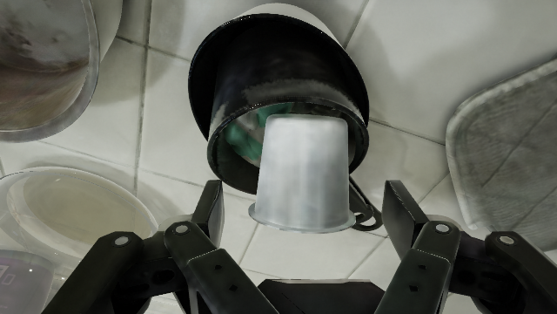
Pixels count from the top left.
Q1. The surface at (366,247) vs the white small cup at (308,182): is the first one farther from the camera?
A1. yep

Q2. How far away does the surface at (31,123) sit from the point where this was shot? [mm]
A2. 198 millimetres

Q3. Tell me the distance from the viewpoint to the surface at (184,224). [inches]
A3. 4.9 inches

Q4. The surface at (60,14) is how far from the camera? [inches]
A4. 8.1 inches

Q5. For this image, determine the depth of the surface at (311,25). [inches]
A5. 6.0 inches

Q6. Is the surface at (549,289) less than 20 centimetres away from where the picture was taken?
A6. yep

